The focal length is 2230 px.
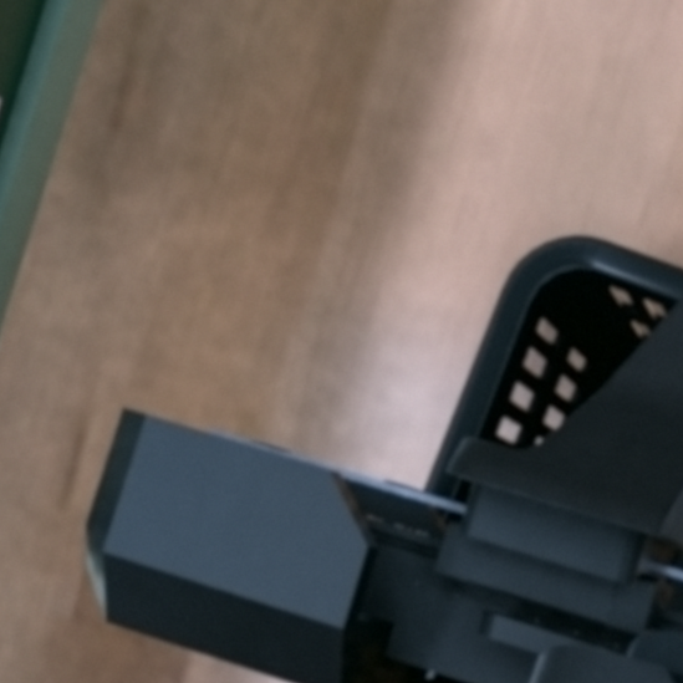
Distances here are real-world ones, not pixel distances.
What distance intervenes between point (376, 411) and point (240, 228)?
52mm

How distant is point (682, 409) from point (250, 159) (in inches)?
8.94

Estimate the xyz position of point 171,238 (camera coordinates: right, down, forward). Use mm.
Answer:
(-38, -23, 503)

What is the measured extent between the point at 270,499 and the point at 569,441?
0.126 ft

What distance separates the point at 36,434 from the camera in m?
0.509

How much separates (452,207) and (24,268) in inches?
3.97

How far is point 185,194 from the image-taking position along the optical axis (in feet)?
1.651

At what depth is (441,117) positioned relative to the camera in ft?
1.601

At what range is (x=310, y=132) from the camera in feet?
1.628

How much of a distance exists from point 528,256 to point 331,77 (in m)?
0.097

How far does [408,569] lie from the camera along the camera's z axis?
0.305m

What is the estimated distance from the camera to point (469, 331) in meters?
0.483

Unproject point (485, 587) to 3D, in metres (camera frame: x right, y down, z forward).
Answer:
(0.019, 0.032, 0.297)

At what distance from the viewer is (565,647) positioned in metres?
0.230

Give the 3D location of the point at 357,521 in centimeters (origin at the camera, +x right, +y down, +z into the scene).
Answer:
(0.2, 2.3, 28.2)

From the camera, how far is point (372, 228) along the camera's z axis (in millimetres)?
490

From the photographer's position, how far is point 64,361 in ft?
1.667
